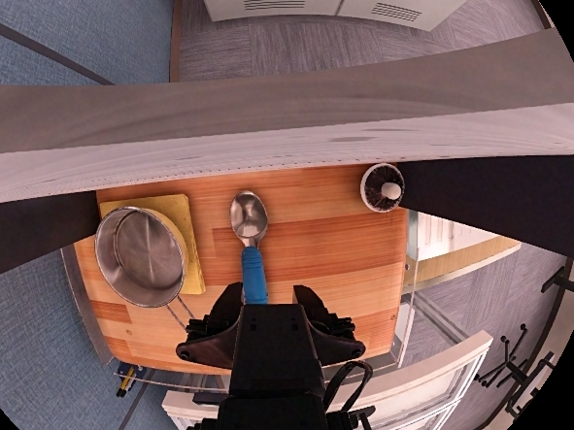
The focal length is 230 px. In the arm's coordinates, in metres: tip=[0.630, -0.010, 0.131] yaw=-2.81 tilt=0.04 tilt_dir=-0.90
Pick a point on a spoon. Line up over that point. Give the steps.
Spoon: at (255, 221)
Going straight down, the gripper lands at: (268, 267)
Offset right in the image ≈ -0.012 m
Offset up in the image ≈ 0.048 m
Image right, in the arm's axes = (cos(yaw), sin(yaw)) = (cos(-2.81), sin(-2.81)) = (-0.946, -0.326)
Image up, in the arm's axes = (-sin(yaw), cos(yaw)) = (0.326, -0.946)
Move = offset right * image right + offset up * image up = -0.012 * (-0.946, -0.326) + 0.048 * (0.326, -0.946) = (0.027, -0.041) m
New position = tip + move = (0.630, -0.010) + (0.027, -0.041) = (0.657, -0.051) m
Length of the move = sqrt(0.027^2 + (-0.041)^2) = 0.049 m
Already lined up (within 0.02 m)? 0.049 >= 0.02, so no
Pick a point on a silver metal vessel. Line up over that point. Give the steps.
Silver metal vessel: at (157, 248)
Going straight down, the gripper lands at: (268, 267)
Offset right in the image ≈ -0.111 m
Offset up in the image ≈ 0.019 m
Image right, in the arm's axes = (cos(yaw), sin(yaw)) = (cos(-2.81), sin(-2.81)) = (-0.946, -0.326)
Image up, in the arm's axes = (-sin(yaw), cos(yaw)) = (0.326, -0.946)
Move = offset right * image right + offset up * image up = -0.111 * (-0.946, -0.326) + 0.019 * (0.326, -0.946) = (0.111, 0.018) m
New position = tip + move = (0.630, -0.010) + (0.111, 0.018) = (0.741, 0.008) m
Length of the move = sqrt(0.111^2 + 0.018^2) = 0.112 m
Already lined up (within 0.02 m)? 0.112 >= 0.02, so no
